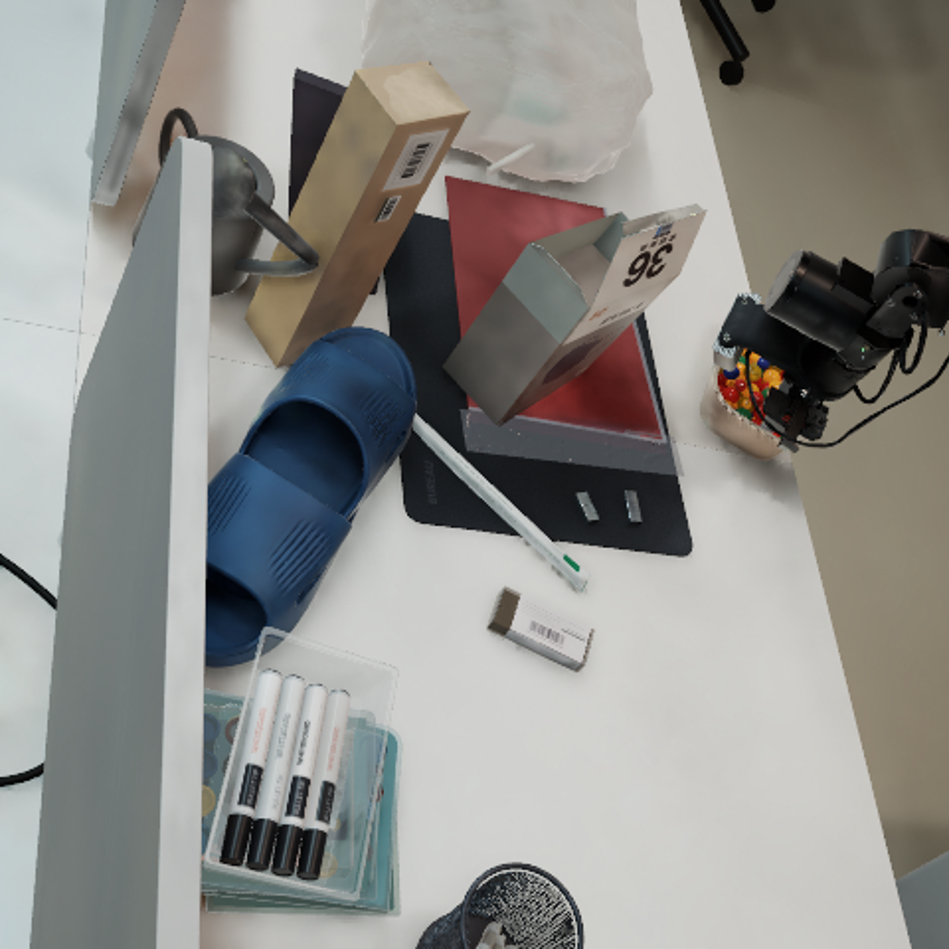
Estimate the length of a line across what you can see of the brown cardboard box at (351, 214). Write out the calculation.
Actual size ≈ 8.9 cm
Edges: (302, 187), (398, 240)
Size in pixels = √((398 − 302)² + (240 − 187)²) = 110 px
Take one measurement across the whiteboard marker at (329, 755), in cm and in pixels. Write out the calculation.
Actual size ≈ 10.2 cm
Edges: (316, 828), (341, 690)
Size in pixels = √((341 − 316)² + (828 − 690)²) = 140 px
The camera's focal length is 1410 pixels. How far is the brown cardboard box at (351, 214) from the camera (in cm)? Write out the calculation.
Distance from the camera = focal length × actual size ÷ size in pixels = 1410 × 8.9 ÷ 110 = 114.1 cm
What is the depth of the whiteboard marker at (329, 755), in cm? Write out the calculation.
Distance from the camera = focal length × actual size ÷ size in pixels = 1410 × 10.2 ÷ 140 = 102.7 cm
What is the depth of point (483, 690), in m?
1.15
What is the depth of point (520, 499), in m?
1.27
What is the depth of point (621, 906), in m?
1.10
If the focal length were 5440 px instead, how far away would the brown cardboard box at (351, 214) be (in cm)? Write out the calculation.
Distance from the camera = focal length × actual size ÷ size in pixels = 5440 × 8.9 ÷ 110 = 440.1 cm
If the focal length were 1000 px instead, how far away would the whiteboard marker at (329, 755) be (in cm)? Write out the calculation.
Distance from the camera = focal length × actual size ÷ size in pixels = 1000 × 10.2 ÷ 140 = 72.9 cm
